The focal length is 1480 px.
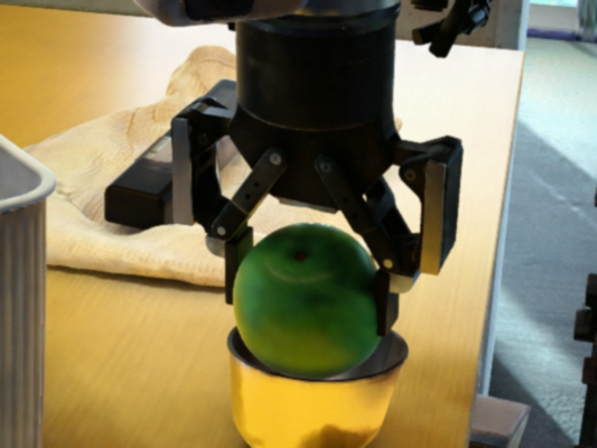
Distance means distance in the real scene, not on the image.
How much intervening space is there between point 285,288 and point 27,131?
529 millimetres

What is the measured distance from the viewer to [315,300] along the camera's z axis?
0.712 m

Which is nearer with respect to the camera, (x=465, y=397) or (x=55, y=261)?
(x=465, y=397)

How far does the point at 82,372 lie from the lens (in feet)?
2.793

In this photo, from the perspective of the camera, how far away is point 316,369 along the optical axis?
2.401 feet

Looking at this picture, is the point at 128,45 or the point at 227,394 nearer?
the point at 227,394

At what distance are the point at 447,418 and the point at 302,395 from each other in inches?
4.52

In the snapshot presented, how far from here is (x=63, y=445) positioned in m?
0.783

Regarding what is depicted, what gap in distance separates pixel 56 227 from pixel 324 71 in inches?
14.49

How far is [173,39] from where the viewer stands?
141.7 cm

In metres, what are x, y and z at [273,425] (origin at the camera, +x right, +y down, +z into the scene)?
(-0.013, 0.102, 0.754)

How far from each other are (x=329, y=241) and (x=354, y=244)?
0.043 feet

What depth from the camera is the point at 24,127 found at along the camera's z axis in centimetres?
119.7

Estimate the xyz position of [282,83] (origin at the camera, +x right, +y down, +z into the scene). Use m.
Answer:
(-0.007, -0.063, 0.665)

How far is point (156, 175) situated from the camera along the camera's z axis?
101.6 centimetres

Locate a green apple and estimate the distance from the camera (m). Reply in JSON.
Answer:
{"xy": [294, 314], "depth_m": 0.714}

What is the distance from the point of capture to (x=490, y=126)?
48.64 inches

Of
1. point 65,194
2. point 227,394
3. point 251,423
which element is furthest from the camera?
point 65,194
